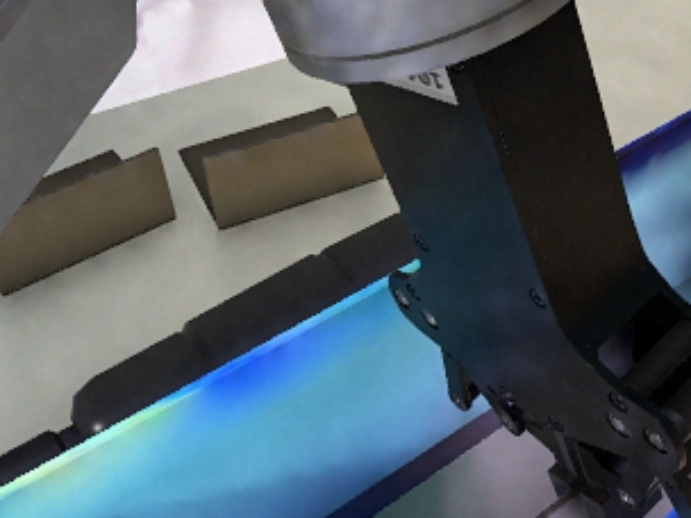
Which is at a greater distance from the camera, the spot at pixel <312, 421> or the bracket at <296, 171>? bracket at <296, 171>
Can you tell if the spot at pixel <453, 369> is more than 20 inches away from the camera? No
Judging from the image, how far is the spot at pixel <312, 421> from the spot at pixel <117, 101>? Report lengths in inches. Leave out the unit. 70.1
